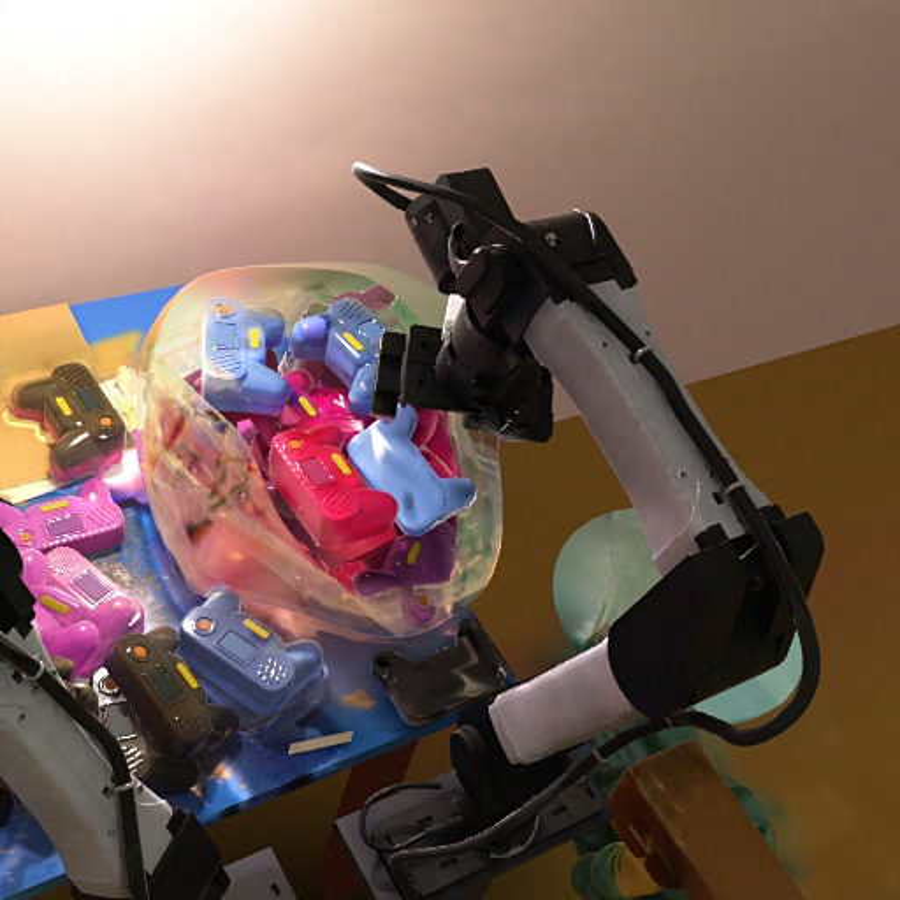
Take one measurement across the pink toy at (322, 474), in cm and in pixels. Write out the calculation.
Physical span ~ 11.7 cm
Opposite edges: (290, 429), (367, 537)
Apparent span = sqrt((367 - 290)**2 + (537 - 429)**2) = 133 px
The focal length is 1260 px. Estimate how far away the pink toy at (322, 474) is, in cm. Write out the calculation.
Depth = focal length * physical span / apparent span = 1260 * 11.7 / 133 = 110.8 cm
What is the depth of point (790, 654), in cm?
186.7
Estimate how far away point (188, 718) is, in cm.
101.3
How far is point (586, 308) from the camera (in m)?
0.747
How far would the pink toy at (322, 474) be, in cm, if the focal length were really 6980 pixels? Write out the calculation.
Depth = focal length * physical span / apparent span = 6980 * 11.7 / 133 = 614.0 cm
